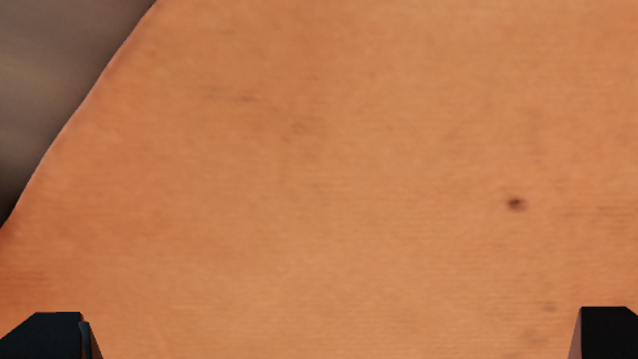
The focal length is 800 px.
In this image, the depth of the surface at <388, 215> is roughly 180 mm.
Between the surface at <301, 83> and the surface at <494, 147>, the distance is 43 mm.
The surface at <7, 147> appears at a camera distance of 172 mm.
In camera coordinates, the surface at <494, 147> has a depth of 165 mm.
